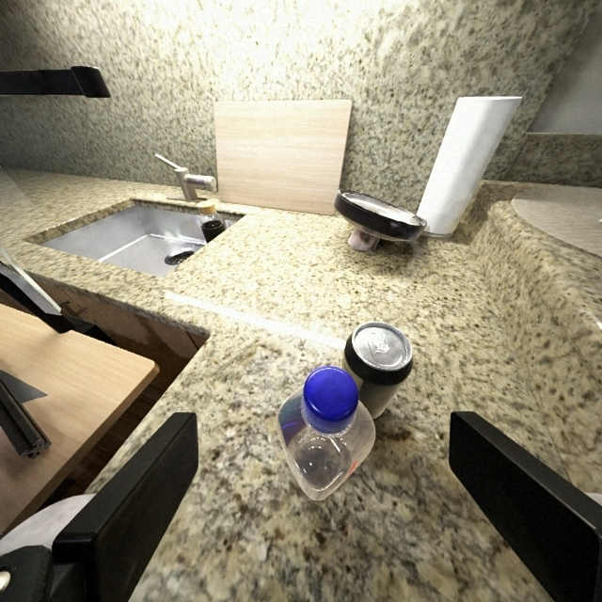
Any idea how far the cutting board at (x=267, y=153) is from the paper towel roll at (x=468, y=132), in cm? No need to be exact.
Answer: 55 cm.
Along the viewing direction, how far away is point (x=375, y=240), in cm? No need to be exact.
Answer: 54 cm.
How much distance separates the camera from the clear water bottle at (x=307, y=457), in cm? No need to be exact.
Answer: 13 cm.
Work out how far the clear water bottle at (x=307, y=457) is from point (x=375, y=240). Answer in cm. No need to be exact.
Answer: 52 cm.
